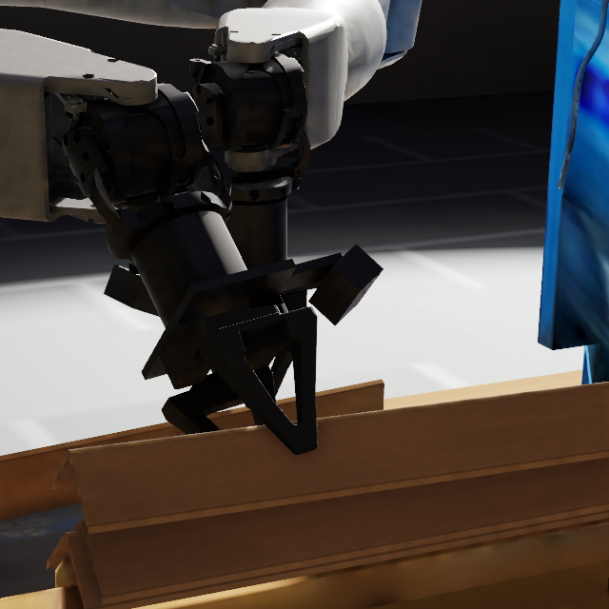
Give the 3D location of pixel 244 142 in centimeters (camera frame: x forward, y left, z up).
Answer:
(126.2, 4.2, 11.2)

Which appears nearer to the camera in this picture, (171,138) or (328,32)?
(171,138)

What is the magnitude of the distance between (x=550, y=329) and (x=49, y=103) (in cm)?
57.7

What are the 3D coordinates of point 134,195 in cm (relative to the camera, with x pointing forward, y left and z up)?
(108.4, 10.0, 6.4)

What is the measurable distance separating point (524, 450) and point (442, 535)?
6.8 centimetres

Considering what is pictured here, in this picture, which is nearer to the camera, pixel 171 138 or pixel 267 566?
pixel 267 566

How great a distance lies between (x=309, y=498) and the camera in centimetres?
98.3

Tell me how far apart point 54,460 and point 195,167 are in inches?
10.79

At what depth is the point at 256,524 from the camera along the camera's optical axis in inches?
39.14

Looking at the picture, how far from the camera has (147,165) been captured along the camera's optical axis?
1062 mm

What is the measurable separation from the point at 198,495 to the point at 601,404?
26.3 centimetres

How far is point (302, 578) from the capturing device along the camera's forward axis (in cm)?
99.6

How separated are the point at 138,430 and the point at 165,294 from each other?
0.903ft

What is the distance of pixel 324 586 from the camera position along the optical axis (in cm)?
100.3

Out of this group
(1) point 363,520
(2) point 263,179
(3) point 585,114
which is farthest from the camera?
(3) point 585,114

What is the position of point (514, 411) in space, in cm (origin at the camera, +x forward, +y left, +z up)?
(105.5, -12.1, -6.2)

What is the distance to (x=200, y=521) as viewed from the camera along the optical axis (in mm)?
983

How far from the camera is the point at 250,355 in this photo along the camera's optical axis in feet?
3.28

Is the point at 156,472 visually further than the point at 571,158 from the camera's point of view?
No

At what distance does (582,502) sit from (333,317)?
183 mm

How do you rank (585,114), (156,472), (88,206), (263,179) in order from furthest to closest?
(585,114) → (263,179) → (88,206) → (156,472)

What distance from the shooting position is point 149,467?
957mm

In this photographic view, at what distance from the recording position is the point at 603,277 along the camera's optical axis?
1544 millimetres
